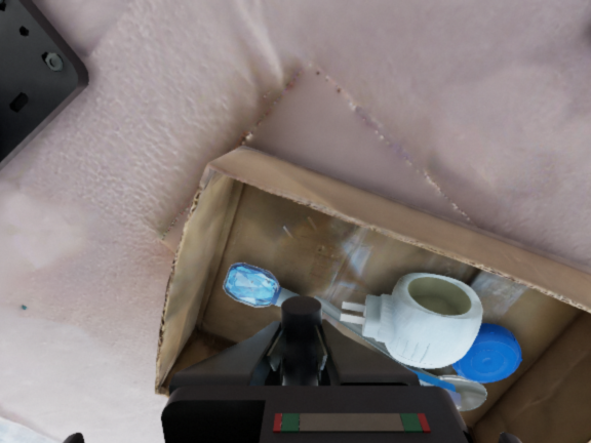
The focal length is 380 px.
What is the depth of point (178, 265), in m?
0.206
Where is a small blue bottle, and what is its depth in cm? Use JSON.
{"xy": [255, 293], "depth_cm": 26.6}
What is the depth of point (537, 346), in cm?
28.1
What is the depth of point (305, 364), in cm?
15.9
